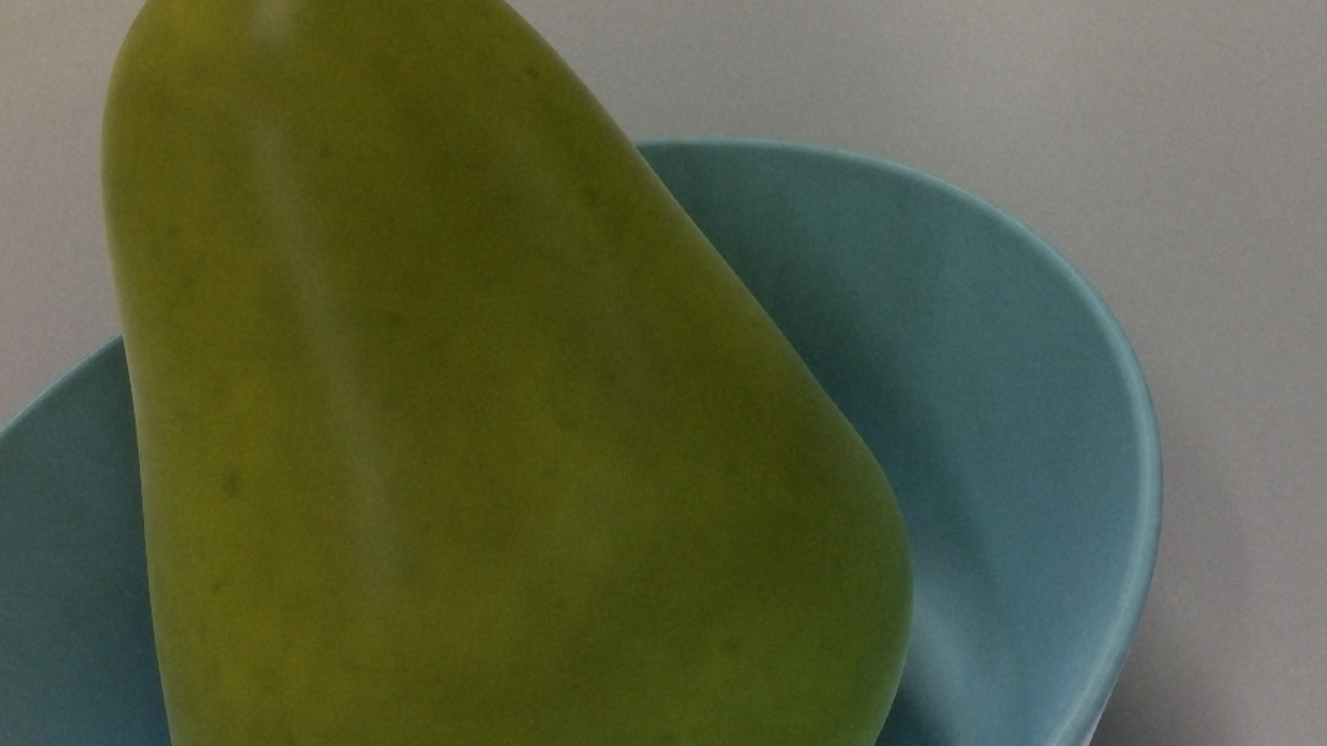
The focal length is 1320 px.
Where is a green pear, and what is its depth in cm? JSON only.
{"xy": [377, 535], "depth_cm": 9.1}
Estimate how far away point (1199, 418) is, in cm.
16.7
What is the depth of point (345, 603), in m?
0.09
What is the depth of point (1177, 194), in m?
0.21
